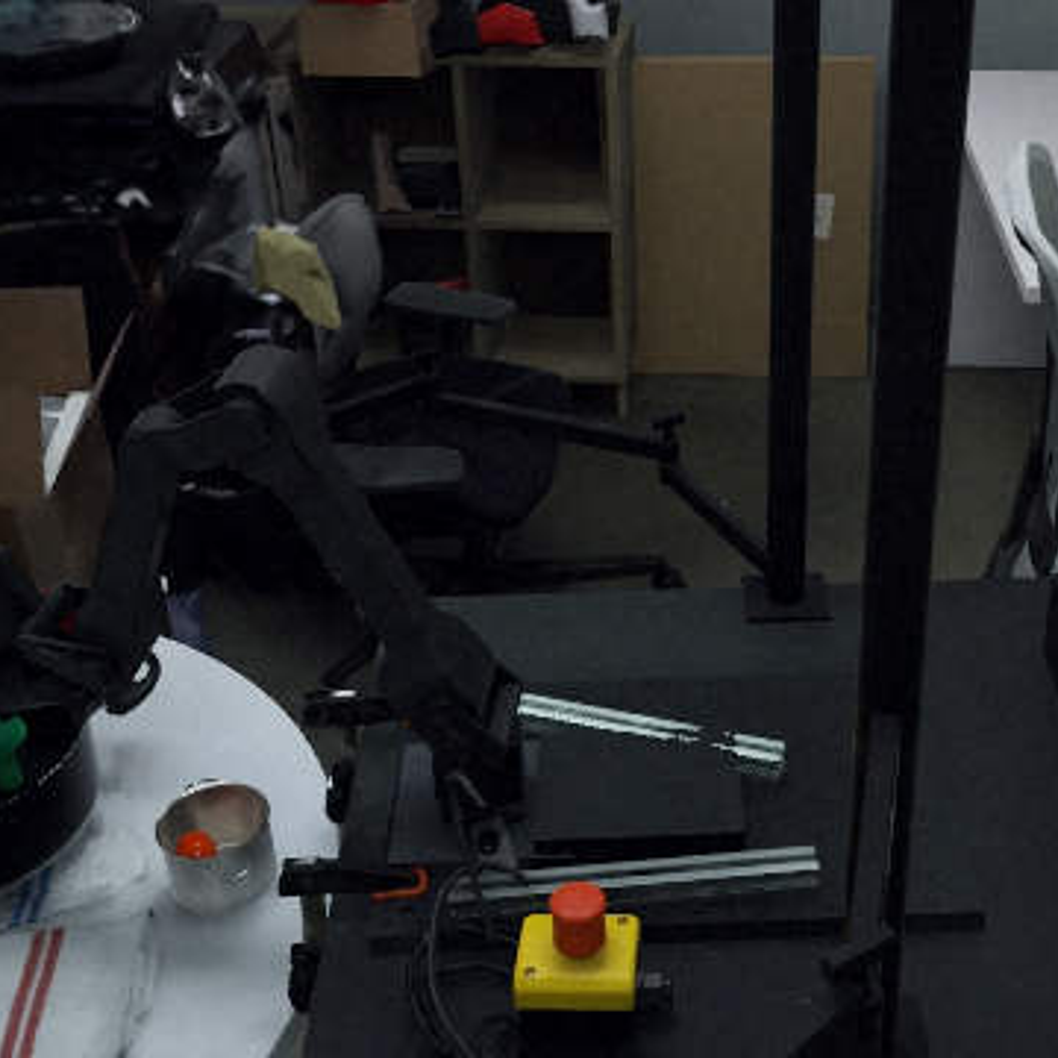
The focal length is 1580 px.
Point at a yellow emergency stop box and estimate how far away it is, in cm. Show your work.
Location: (574, 991)
Edges: (515, 978), (673, 978)
Size in pixels = 673 - 515 = 158 px
True size ≈ 11.2 cm
Depth = focal length * true size / size in pixels = 1580 * 11.2 / 158 = 112.0 cm
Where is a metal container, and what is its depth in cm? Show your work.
Location: (189, 880)
Edges: (206, 779), (226, 913)
Size in pixels = sqrt((226 - 206)^2 + (913 - 779)^2) = 135 px
True size ≈ 11.8 cm
Depth = focal length * true size / size in pixels = 1580 * 11.8 / 135 = 138.1 cm
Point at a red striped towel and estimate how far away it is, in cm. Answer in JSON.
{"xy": [63, 994], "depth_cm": 124.3}
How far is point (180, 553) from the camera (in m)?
2.859
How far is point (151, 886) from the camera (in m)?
1.354
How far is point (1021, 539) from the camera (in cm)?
219.6
